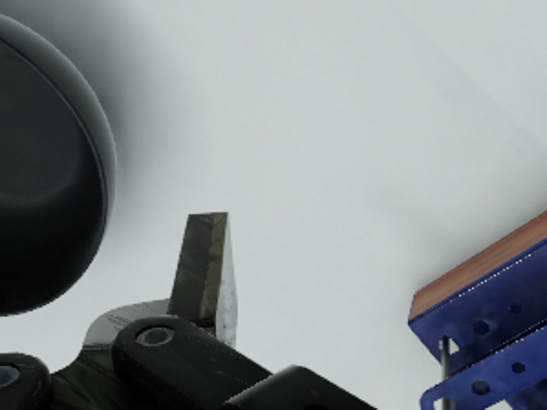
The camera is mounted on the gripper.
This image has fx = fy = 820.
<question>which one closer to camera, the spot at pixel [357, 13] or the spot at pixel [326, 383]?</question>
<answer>The spot at pixel [326, 383]</answer>
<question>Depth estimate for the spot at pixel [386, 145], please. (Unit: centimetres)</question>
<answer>42.4 cm</answer>
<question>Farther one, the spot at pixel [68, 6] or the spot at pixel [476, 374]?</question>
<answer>The spot at pixel [68, 6]</answer>
